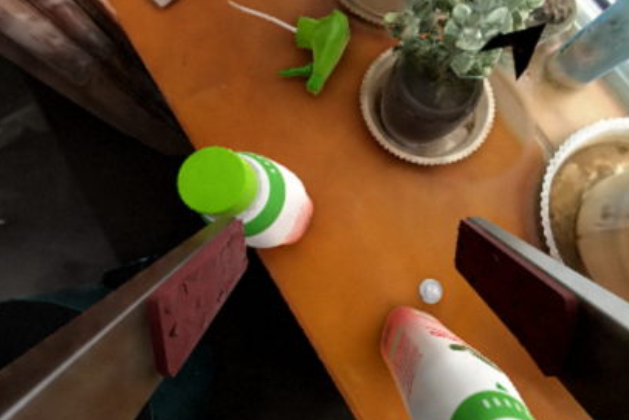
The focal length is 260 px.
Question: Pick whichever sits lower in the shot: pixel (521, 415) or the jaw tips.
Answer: Pixel (521, 415) is lower in the shot.

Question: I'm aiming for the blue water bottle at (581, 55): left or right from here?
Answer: Right, no doubt.

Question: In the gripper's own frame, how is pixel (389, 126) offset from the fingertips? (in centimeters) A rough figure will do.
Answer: Move the gripper 5 cm to the right, 4 cm up and 24 cm forward.

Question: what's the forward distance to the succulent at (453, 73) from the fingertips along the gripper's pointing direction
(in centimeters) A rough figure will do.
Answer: The succulent at (453, 73) is 23 cm ahead.

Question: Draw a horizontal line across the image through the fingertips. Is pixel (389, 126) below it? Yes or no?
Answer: No.

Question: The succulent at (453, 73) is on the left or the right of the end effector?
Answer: Right!

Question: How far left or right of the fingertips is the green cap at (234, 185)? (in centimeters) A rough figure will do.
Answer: Maybe 5 cm to the left.

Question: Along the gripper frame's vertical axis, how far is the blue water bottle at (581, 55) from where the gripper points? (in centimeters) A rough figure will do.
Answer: Go 12 cm up.

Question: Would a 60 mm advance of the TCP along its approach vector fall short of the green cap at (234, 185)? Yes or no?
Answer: No.

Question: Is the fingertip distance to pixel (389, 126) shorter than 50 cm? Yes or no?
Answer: Yes.

